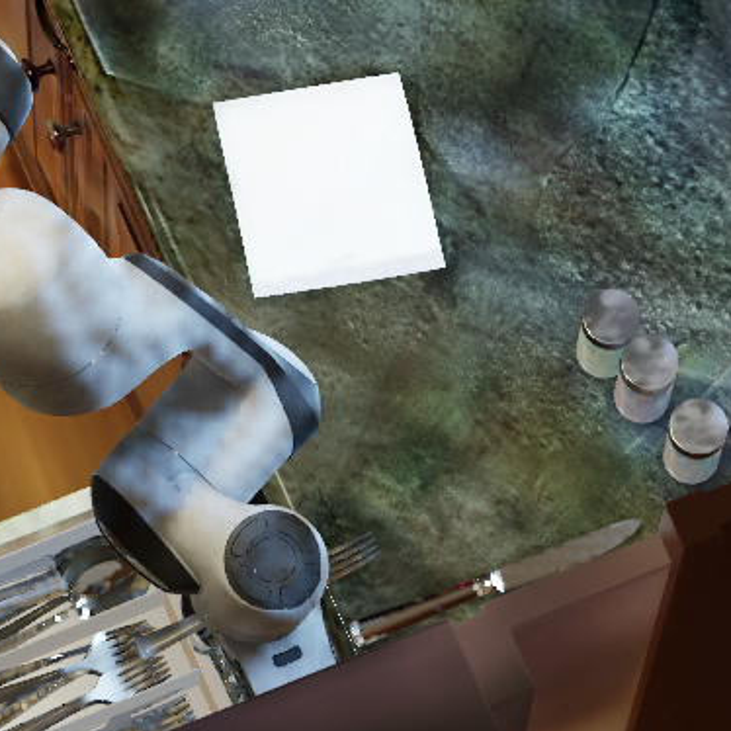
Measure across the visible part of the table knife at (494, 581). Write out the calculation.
True size ≈ 23.0 cm
Opposite edges: (351, 635), (636, 528)
Size in the image = sqrt((636 - 351)^2 + (635 - 528)^2) = 304 px
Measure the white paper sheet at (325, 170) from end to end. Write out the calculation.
True size ≈ 15.9 cm
Opposite edges: (309, 88), (348, 283)
Size in the image = sqrt((348 - 309)^2 + (283 - 88)^2) = 199 px
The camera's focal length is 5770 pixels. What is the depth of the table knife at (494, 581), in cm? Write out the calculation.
Distance = focal length * true size / size in the image = 5770 * 23.0 / 304 = 436.5 cm
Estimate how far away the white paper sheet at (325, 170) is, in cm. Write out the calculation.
Distance = focal length * true size / size in the image = 5770 * 15.9 / 199 = 461.0 cm
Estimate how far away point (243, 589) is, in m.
3.97
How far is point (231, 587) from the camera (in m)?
3.97
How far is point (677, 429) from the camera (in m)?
4.27
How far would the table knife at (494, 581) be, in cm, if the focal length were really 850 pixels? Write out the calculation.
Distance = focal length * true size / size in the image = 850 * 23.0 / 304 = 64.3 cm
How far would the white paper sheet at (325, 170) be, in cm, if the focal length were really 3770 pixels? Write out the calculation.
Distance = focal length * true size / size in the image = 3770 * 15.9 / 199 = 301.2 cm
